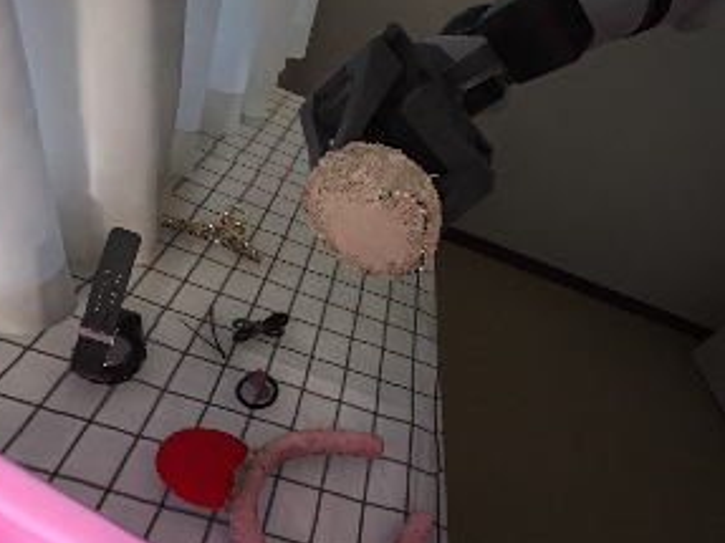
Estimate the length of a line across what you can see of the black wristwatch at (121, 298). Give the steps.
Actual size: about 12.4 cm
Endpoints: (101, 383), (138, 234)
Size in pixels = sqrt((138 - 101)^2 + (383 - 234)^2) = 154 px
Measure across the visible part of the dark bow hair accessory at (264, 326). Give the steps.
Actual size: about 5.7 cm
Endpoints: (234, 332), (285, 323)
Size in pixels = sqrt((285 - 234)^2 + (332 - 323)^2) = 52 px
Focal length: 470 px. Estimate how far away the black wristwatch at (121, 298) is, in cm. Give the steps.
Depth = focal length * actual size / size in pixels = 470 * 12.4 / 154 = 37.8 cm
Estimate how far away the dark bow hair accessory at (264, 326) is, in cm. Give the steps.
Depth = focal length * actual size / size in pixels = 470 * 5.7 / 52 = 51.5 cm
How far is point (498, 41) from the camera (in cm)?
24.8
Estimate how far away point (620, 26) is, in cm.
40.8
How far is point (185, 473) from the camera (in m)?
0.338
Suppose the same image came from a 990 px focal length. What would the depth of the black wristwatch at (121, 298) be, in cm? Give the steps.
Depth = focal length * actual size / size in pixels = 990 * 12.4 / 154 = 79.7 cm
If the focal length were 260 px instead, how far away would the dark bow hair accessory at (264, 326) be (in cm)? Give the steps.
Depth = focal length * actual size / size in pixels = 260 * 5.7 / 52 = 28.5 cm
